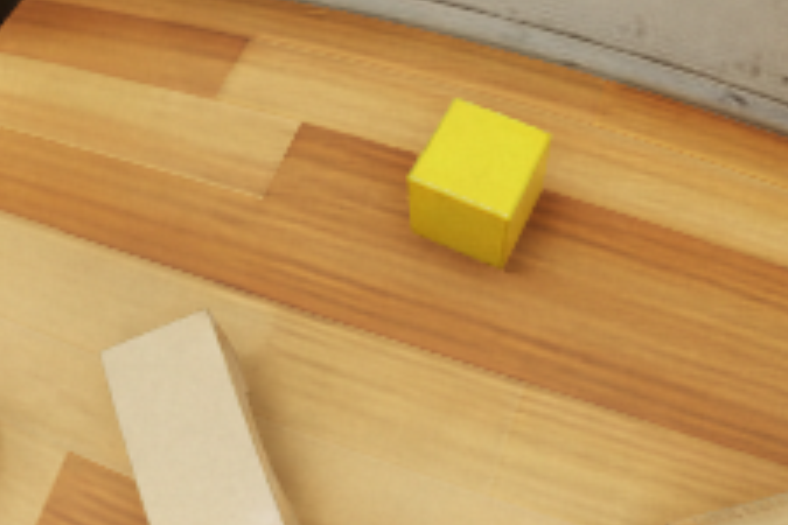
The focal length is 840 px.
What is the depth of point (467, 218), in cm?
21.2
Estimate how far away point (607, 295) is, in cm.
22.7
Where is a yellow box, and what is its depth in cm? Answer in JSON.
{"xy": [464, 208], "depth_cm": 20.9}
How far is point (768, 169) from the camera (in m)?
0.241
